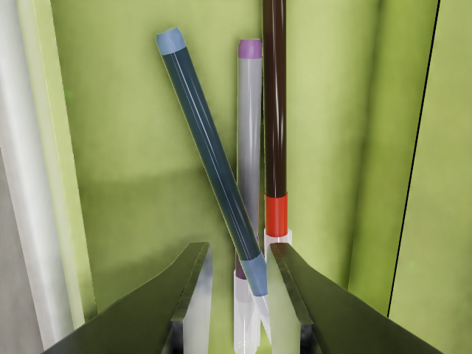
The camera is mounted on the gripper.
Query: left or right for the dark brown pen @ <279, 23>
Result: Right.
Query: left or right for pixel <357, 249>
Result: Right.
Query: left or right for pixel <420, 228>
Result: Right.
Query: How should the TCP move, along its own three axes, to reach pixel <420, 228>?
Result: Right: 0.061 meters; up: 0.017 meters; forward: 0.007 meters.
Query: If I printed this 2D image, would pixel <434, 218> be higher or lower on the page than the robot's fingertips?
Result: Higher.
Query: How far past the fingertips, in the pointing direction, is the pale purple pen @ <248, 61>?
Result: 0.014 meters.
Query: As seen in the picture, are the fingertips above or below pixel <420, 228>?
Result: Below.
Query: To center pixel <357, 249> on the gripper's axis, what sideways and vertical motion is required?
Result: Right: 0.062 meters; down: 0.016 meters.
